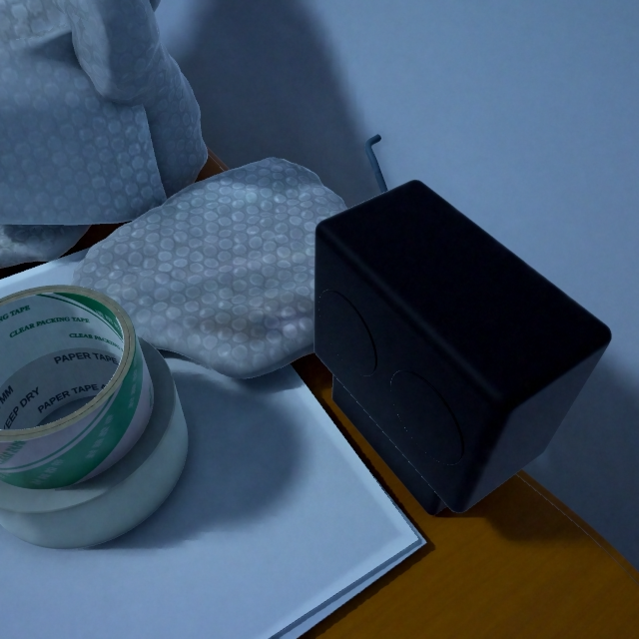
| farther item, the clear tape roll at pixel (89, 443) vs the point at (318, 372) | point at (318, 372) |
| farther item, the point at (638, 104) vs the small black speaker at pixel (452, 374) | point at (638, 104) |
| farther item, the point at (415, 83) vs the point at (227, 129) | point at (227, 129) |
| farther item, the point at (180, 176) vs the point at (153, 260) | point at (180, 176) |
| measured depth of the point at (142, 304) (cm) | 38 |
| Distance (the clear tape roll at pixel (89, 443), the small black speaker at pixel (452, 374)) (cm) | 16 |
